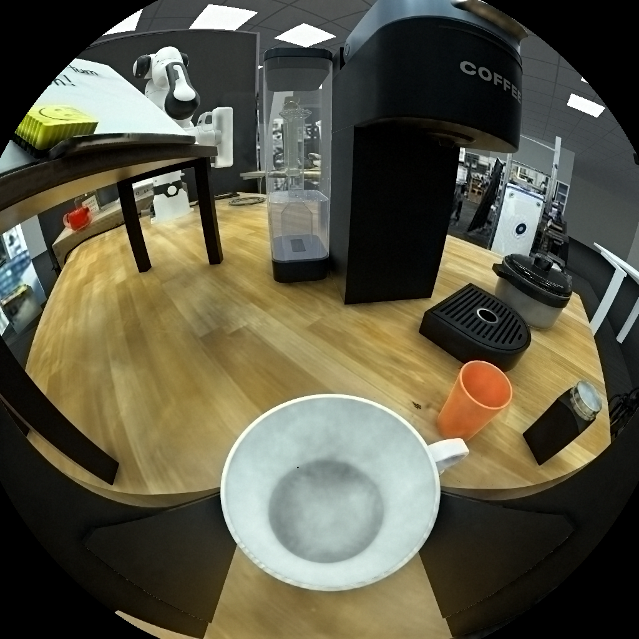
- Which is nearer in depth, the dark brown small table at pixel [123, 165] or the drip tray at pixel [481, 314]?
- The dark brown small table, I think.
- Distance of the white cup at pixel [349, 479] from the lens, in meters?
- Approximately 0.123 meters.
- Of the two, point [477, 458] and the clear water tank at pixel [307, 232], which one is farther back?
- the clear water tank at pixel [307, 232]
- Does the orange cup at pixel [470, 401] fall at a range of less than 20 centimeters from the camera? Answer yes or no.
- Yes.
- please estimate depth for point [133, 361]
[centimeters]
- It's 20.8 centimeters away.
